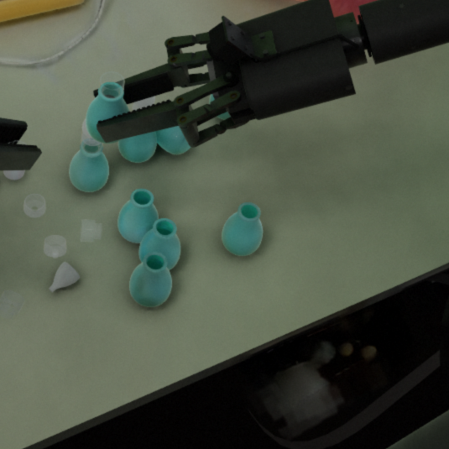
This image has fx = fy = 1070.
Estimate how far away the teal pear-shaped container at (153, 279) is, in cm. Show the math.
Real size ≈ 3.6 cm
Opposite edges: (130, 279), (171, 279)
Size in the image = 171 - 130 = 41 px
Depth = focal length * real size / size in the image = 1070 * 3.6 / 41 = 94.0 cm
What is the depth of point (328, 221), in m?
1.02
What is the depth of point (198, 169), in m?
1.03
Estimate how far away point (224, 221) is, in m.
1.00
